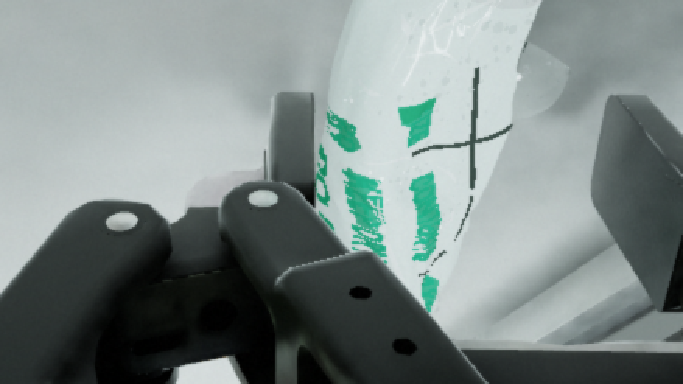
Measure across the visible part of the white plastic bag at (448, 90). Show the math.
Real span ≈ 3.6 cm
Edges: (342, 30), (511, 126)
Span in the image = sqrt((511 - 342)^2 + (126 - 30)^2) = 194 px
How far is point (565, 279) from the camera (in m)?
0.235
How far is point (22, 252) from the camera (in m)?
0.226
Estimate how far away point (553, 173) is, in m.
0.201
